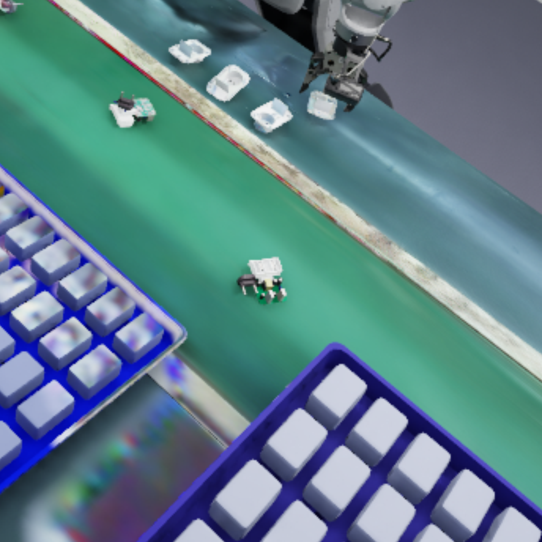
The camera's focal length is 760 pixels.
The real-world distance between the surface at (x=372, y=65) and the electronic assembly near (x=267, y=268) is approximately 7.0 feet.
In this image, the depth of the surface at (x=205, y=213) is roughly 4.1 feet.
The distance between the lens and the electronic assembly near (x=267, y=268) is 3.8 feet.
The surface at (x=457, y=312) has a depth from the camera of 4.1 feet.
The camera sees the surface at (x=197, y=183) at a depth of 4.2 feet.
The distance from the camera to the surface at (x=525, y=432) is 3.7 feet.
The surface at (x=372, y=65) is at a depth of 10.1 feet.
